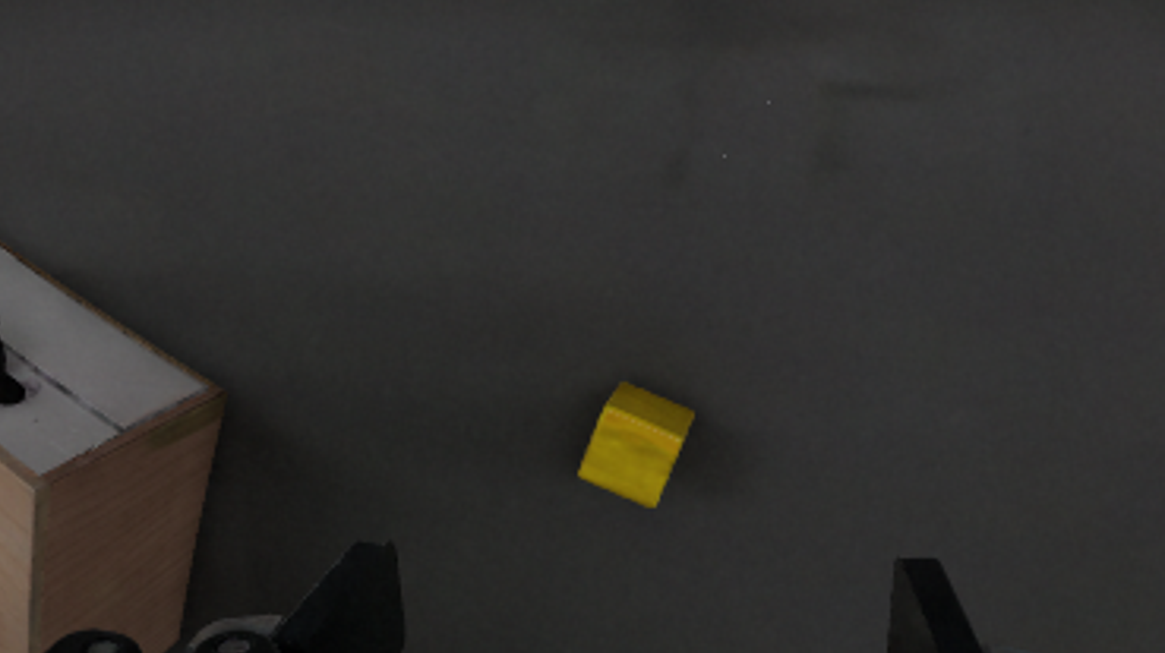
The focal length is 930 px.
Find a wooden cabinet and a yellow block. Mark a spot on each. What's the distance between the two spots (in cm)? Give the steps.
Wooden cabinet: pixel (52, 417), depth ≈ 48.9 cm
Yellow block: pixel (629, 468), depth ≈ 52.3 cm
Gap in the image plane ≈ 36.9 cm
Depth gap = 52.3 − 48.9 = 3.4 cm
Total distance = √(gap in the image plane² + depth gap²) = √(36.9² + 3.4²) = 37.1 cm
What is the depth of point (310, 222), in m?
0.588
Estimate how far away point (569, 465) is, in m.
0.585
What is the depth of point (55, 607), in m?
0.471
